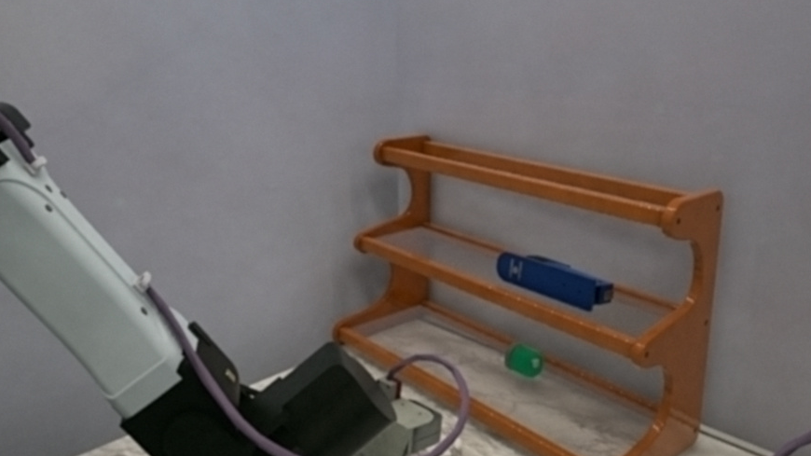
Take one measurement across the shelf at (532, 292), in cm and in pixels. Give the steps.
Actual size ≈ 34.3 cm
Edge pixels: (505, 437), (556, 166)
Apparent size = √((556 - 505)² + (437 - 166)²) = 276 px
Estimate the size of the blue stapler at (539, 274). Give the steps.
Actual size ≈ 15.3 cm
Edge pixels: (497, 259), (611, 300)
Apparent size = √((611 - 497)² + (300 - 259)²) = 121 px
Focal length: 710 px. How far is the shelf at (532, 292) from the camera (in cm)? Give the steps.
Distance = focal length · actual size / apparent size = 710 · 34.3 / 276 = 88.2 cm
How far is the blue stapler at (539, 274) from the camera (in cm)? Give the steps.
Distance = focal length · actual size / apparent size = 710 · 15.3 / 121 = 89.8 cm
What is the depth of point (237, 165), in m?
0.979
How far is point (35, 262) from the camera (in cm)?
42.3
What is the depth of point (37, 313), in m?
0.431
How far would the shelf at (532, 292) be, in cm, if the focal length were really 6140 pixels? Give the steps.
Distance = focal length · actual size / apparent size = 6140 · 34.3 / 276 = 763.1 cm
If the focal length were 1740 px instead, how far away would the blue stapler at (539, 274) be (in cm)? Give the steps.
Distance = focal length · actual size / apparent size = 1740 · 15.3 / 121 = 220.0 cm
